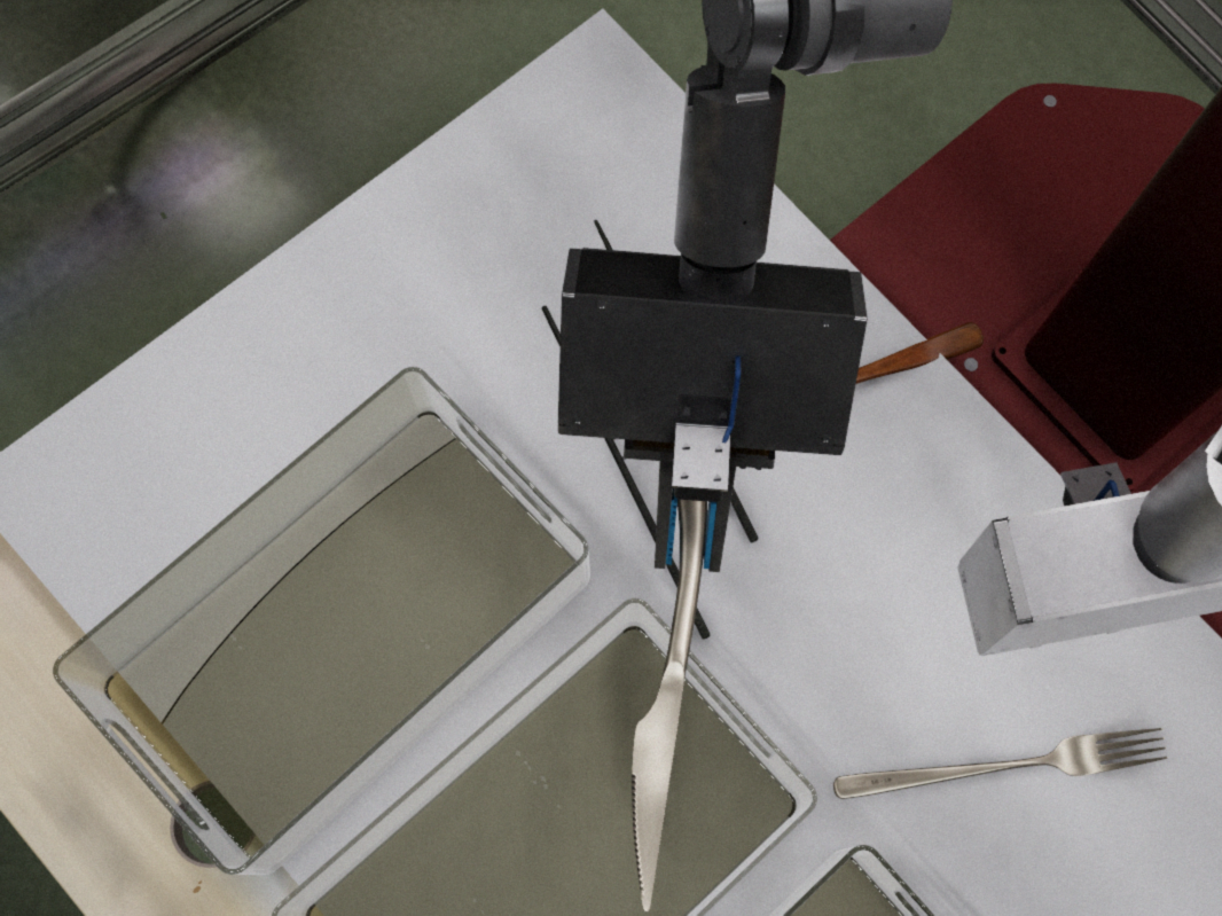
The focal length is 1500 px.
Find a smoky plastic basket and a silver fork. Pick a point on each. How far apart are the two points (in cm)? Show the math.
Smoky plastic basket: pixel (336, 580), depth: about 89.8 cm
Silver fork: pixel (1081, 762), depth: about 90.2 cm
Offset in the image plane: about 46.2 cm
Depth offset = 90.2 - 89.8 = 0.4 cm
Distance = sqrt(offset in the image plane^2 + depth offset^2) = sqrt(46.2^2 + 0.4^2) = 46.2 cm
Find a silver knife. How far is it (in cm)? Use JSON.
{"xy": [650, 733], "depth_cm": 78.9}
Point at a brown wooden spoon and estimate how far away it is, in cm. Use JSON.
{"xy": [953, 344], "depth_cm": 96.9}
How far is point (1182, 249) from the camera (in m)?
1.014
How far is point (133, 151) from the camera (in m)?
1.628
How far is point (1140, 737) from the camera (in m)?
0.909
